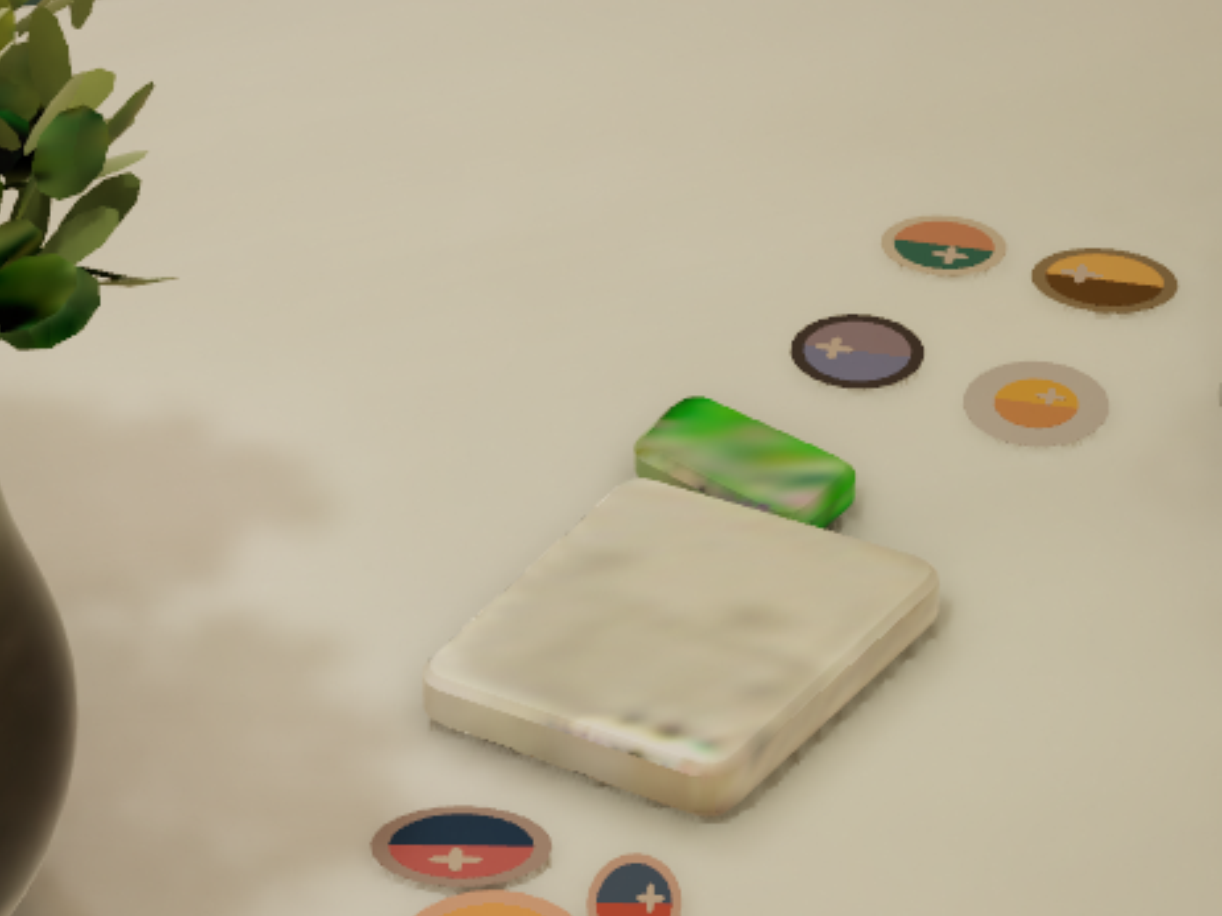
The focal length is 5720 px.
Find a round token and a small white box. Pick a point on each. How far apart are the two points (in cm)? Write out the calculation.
Round token: pixel (901, 355), depth ≈ 222.6 cm
Small white box: pixel (790, 624), depth ≈ 206.5 cm
Difference in the image plane ≈ 11.6 cm
Depth difference = 222.6 − 206.5 = 16.1 cm
Total distance = √(difference in the image plane² + depth difference²) = √(11.6² + 16.1²) = 19.8 cm
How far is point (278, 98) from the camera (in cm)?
238.3
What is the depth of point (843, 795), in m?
2.027
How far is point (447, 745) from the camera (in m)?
2.056
